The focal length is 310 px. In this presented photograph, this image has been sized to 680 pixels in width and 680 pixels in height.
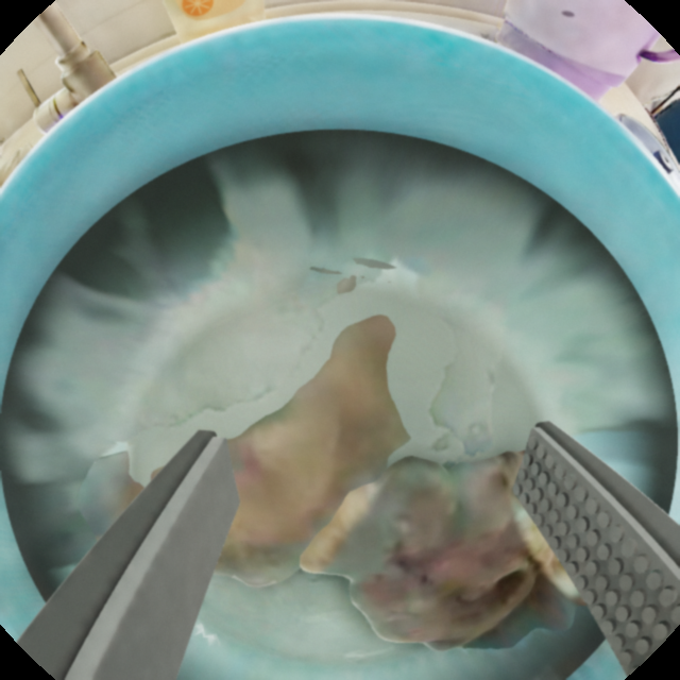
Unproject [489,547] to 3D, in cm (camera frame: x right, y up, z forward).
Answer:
(6.6, -9.3, 10.3)

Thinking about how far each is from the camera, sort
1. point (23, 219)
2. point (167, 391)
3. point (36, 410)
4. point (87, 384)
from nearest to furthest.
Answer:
point (23, 219) → point (36, 410) → point (87, 384) → point (167, 391)

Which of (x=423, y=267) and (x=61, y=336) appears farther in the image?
(x=423, y=267)

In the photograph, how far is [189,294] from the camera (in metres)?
0.115

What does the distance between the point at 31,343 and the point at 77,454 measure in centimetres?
5.8

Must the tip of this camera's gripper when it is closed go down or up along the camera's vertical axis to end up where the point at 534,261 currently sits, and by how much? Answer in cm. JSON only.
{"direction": "up", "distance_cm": 5.6}

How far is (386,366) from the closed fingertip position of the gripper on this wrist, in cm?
5.4

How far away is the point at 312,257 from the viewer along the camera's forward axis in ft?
0.400

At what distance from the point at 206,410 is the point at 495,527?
0.137m

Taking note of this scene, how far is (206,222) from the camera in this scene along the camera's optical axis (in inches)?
3.53

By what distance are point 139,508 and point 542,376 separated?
0.153 metres

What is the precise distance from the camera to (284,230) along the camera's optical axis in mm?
104

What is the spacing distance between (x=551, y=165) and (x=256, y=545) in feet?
0.581

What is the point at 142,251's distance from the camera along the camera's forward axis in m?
0.085

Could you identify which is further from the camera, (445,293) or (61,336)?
(445,293)

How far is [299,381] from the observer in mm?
124

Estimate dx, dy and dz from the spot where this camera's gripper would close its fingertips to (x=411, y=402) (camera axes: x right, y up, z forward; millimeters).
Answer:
(20, 2, 49)

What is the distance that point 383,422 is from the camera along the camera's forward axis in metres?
0.121

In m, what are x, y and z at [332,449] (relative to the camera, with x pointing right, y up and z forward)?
(-0.003, -0.045, 0.119)

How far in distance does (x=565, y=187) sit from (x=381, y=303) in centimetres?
8.5

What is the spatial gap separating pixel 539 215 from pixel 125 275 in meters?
0.137

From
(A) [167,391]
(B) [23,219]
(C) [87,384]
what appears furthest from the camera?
(A) [167,391]

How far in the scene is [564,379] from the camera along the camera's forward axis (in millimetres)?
110

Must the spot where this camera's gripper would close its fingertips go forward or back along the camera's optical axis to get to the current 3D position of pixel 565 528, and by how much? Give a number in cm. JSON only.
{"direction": "back", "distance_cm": 3.4}

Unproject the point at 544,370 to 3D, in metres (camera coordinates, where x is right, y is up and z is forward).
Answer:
(0.094, -0.014, 0.118)

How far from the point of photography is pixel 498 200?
0.256ft

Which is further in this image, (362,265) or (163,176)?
(362,265)
